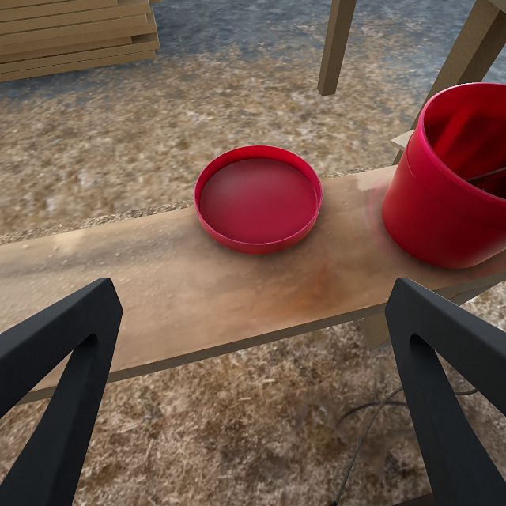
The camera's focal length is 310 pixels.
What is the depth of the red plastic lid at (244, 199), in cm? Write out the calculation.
True size ≈ 12.2 cm
Opposite edges: (193, 199), (321, 199)
Size in the image = 321 − 193 = 128 px
Distance = focal length × true size / size in the image = 310 × 12.2 / 128 = 29.5 cm
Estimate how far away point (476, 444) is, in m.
0.066
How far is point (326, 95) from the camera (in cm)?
148.5
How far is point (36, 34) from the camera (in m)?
1.447
